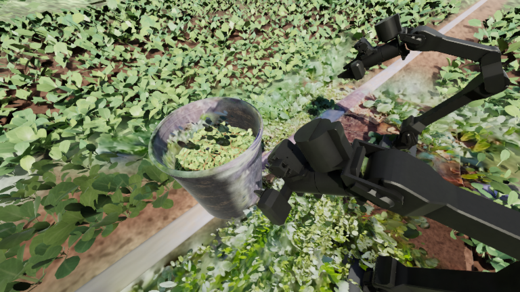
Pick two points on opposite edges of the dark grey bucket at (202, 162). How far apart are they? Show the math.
True span ~ 32.9 cm
Edges: (185, 189), (256, 109)
Apparent span = sqrt((256 - 185)**2 + (189 - 109)**2) = 107 px
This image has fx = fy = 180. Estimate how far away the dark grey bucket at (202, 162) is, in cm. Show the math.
Depth = focal length * true span / apparent span = 180 * 32.9 / 107 = 55.3 cm
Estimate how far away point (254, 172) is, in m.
0.581
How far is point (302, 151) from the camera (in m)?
0.260
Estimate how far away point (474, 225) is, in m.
0.200
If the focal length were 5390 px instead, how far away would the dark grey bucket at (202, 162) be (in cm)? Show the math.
Depth = focal length * true span / apparent span = 5390 * 32.9 / 107 = 1657.3 cm
